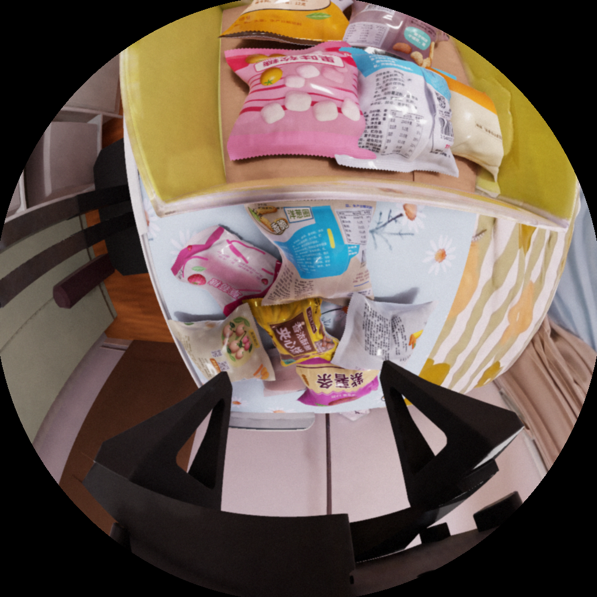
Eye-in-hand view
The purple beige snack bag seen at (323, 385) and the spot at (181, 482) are 8.7 inches apart.
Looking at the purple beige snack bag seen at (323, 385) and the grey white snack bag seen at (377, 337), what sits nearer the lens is the grey white snack bag.
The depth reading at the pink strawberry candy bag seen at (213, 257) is 7.1 inches.
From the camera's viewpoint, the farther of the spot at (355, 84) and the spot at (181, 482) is the spot at (355, 84).
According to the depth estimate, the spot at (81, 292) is 26.2 inches from the camera.
